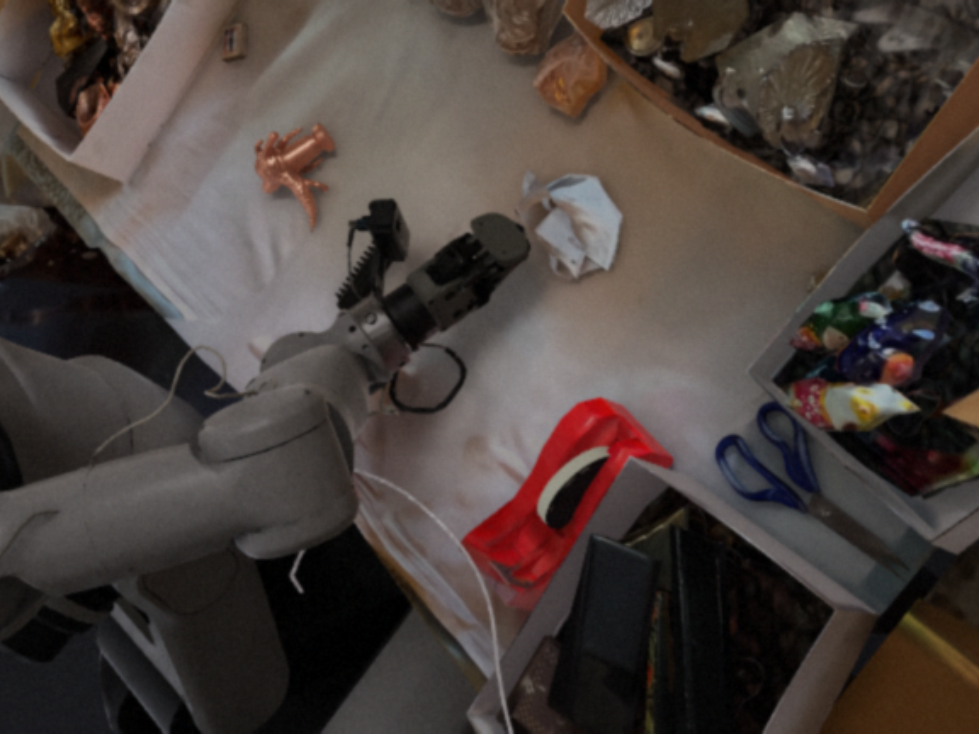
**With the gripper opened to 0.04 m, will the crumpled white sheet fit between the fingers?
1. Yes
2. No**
2

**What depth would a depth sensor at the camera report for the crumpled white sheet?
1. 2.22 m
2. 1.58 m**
2

